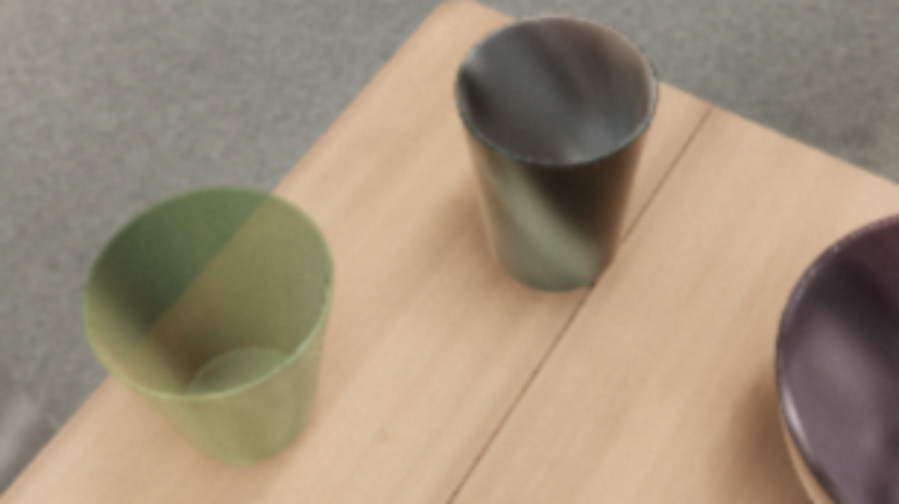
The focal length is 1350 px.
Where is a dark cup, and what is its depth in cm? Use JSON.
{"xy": [534, 186], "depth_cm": 49.0}
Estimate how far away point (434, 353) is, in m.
0.543
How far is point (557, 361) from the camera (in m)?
0.537
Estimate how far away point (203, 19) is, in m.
1.316
